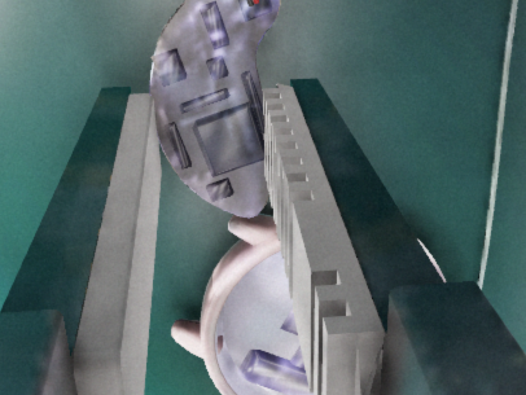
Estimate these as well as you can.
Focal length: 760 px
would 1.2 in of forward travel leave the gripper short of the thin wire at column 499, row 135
No

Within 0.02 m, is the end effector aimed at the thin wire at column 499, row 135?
No

